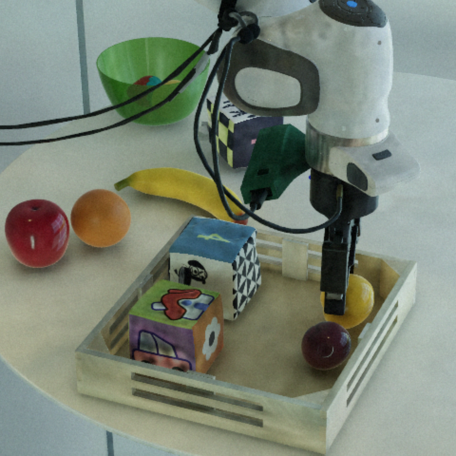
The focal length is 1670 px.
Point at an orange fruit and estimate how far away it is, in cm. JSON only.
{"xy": [98, 225], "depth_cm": 197.4}
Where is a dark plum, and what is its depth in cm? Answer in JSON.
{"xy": [332, 350], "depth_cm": 176.9}
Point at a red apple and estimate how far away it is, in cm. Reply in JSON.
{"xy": [28, 226], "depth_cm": 193.5}
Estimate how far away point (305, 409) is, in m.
1.665
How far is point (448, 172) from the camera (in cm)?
218.4
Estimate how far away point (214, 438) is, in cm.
170.7
